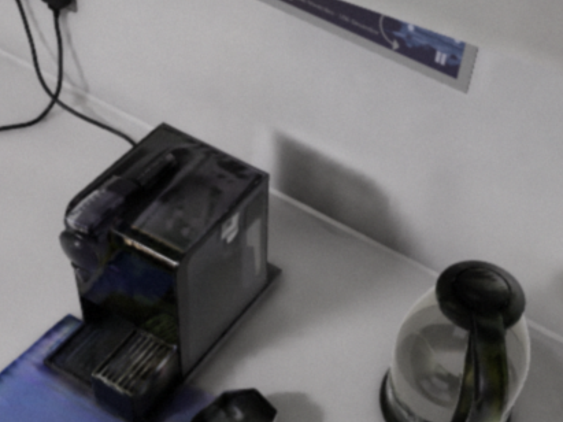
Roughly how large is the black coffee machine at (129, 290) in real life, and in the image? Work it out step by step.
True size ~ 37.0 cm
Edge pixels: (58, 372), (242, 161)
Size in pixels = sqrt((242 - 58)**2 + (372 - 161)**2) = 280 px
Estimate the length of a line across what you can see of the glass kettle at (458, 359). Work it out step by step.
True size ~ 16.2 cm
Edge pixels: (396, 339), (524, 381)
Size in pixels = sqrt((524 - 396)**2 + (381 - 339)**2) = 135 px
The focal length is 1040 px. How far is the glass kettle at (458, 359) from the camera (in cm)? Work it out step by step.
Distance from the camera = focal length * true size / size in pixels = 1040 * 16.2 / 135 = 124.8 cm
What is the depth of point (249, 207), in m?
1.288
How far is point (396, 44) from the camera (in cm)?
129.2
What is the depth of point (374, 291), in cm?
149.7
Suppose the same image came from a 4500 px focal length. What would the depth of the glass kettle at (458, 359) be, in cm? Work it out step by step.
Distance from the camera = focal length * true size / size in pixels = 4500 * 16.2 / 135 = 540.0 cm
